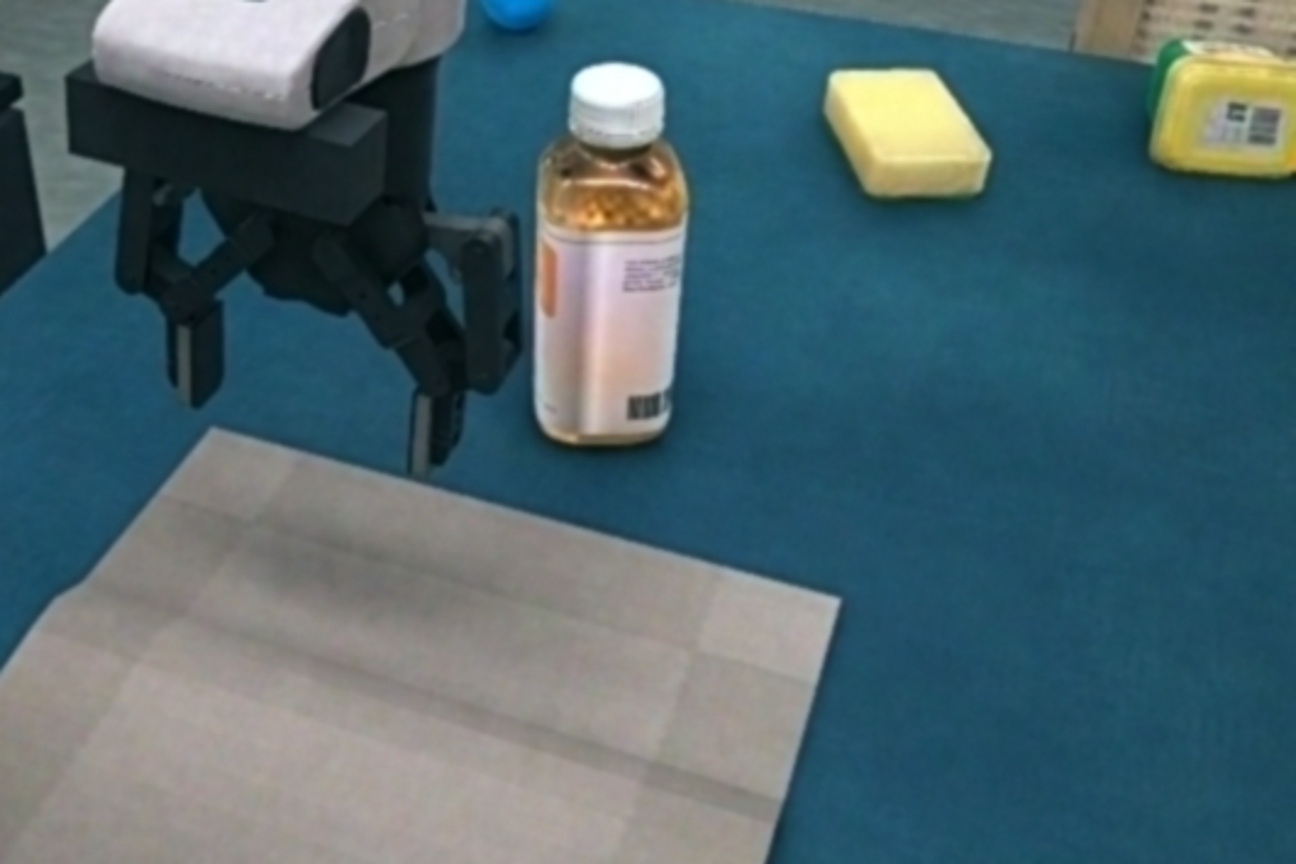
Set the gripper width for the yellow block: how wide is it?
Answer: Roughly 8.9 centimeters.
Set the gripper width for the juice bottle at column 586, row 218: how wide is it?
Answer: Roughly 6.3 centimeters.
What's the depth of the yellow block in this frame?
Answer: Roughly 95.4 centimeters from the viewpoint.
